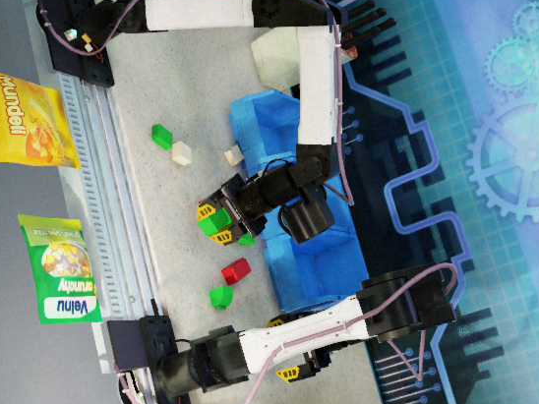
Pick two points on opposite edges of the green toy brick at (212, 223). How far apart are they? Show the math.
Actual size ≈ 5.1 cm
Opposite edges: (201, 229), (227, 216)
Size in pixels = √((227 − 201)² + (229 − 216)²) = 29 px
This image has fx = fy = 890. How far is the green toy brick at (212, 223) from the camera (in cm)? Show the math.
Distance from the camera = focal length × actual size / size in pixels = 890 × 5.1 / 29 = 156.5 cm
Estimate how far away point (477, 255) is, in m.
1.955
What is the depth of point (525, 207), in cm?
190.8
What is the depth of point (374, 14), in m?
1.934
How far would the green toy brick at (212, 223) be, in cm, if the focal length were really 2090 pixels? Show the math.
Distance from the camera = focal length × actual size / size in pixels = 2090 × 5.1 / 29 = 367.6 cm
